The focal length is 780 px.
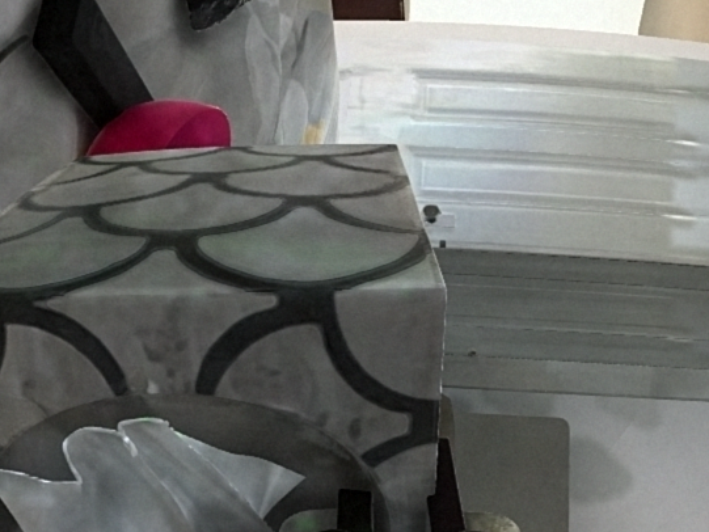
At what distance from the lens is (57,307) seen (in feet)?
0.453

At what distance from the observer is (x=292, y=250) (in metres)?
0.155

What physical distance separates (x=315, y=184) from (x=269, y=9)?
59.8 centimetres

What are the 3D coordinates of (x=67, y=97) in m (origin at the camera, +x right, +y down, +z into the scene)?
(-0.156, -0.095, 0.403)

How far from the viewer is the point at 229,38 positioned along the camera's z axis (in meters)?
0.658

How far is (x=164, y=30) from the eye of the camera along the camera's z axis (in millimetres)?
560

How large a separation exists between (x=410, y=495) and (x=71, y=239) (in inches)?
3.58

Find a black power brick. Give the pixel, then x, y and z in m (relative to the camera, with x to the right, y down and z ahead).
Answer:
(104, 75), at (-0.138, -0.108, 0.412)

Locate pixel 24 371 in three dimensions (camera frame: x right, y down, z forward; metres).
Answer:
(-0.065, 0.020, 0.143)

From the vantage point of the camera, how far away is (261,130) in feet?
2.094

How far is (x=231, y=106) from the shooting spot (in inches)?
24.62

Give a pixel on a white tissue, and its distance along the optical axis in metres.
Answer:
(165, 514), 0.129 metres

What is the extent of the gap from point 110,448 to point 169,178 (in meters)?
0.106

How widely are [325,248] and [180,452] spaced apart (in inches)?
2.14

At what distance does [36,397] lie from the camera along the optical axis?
145 millimetres

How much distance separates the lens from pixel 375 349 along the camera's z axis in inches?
5.68
